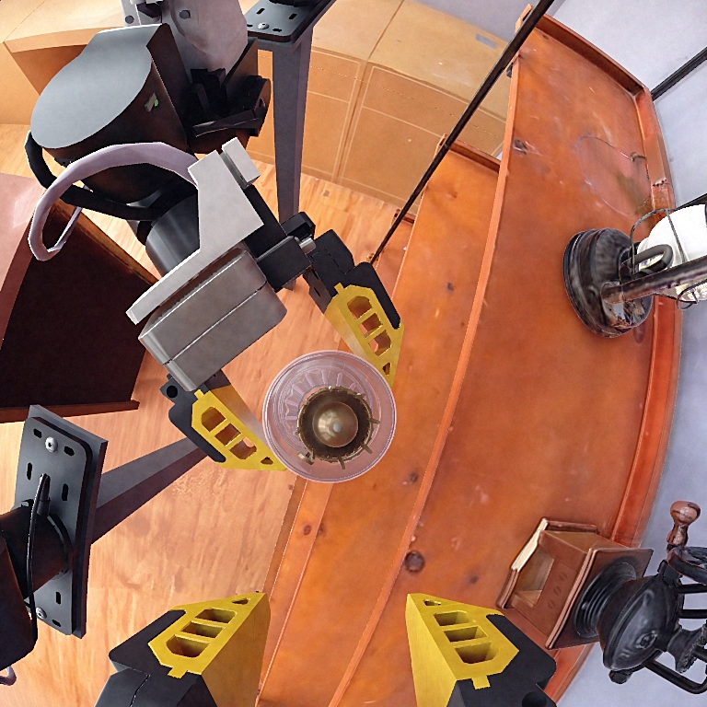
Query: left or right to line up w/ the black lantern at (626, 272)?
Result: Right.
Query: If the hand keeps moving straight where it points, how far until the fingertips are level with the black coffee grinder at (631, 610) in mm?
Result: About 19 mm.
Query: What planar nudge makes the fingers point straight at the black coffee grinder in mm?
Result: 184 mm right, 70 mm down.
Query: Distance from the jaw tips to the brass burner along the approach axis in mm?
Result: About 31 mm.
Query: Distance, please: fingertips to the spot at (40, 441). In mm, please.
Result: About 257 mm.
Query: Along the gripper's pointing direction, how far is the fingertip plane from the black lantern in mm?
Result: About 135 mm.
Query: In the picture from the camera on the wrist, what's the up/down difference between the black lantern and the gripper's direction line in mm?
Result: 148 mm up.
